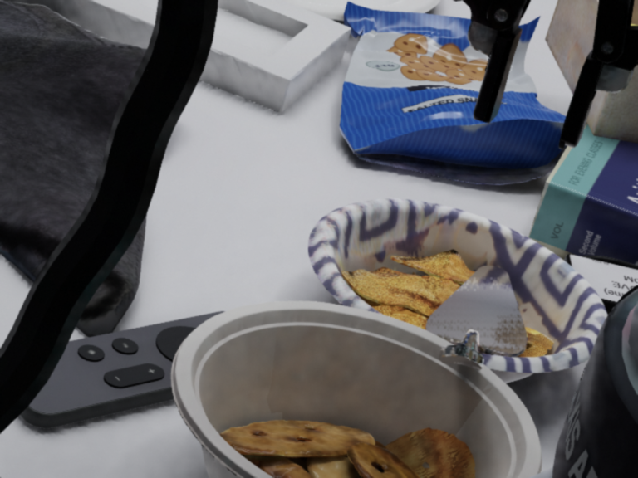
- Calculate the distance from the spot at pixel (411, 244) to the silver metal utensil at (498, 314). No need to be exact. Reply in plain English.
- ~0.08 m
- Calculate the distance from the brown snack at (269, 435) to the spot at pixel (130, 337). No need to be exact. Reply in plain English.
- ~0.10 m
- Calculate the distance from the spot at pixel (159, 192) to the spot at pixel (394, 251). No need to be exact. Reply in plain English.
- ~0.13 m
